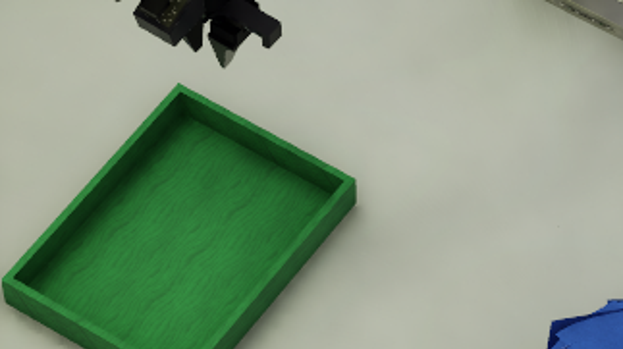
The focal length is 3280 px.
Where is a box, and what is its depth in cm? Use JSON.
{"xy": [188, 178], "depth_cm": 321.1}
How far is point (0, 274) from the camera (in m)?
3.149
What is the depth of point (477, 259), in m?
3.170
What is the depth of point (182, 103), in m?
3.240
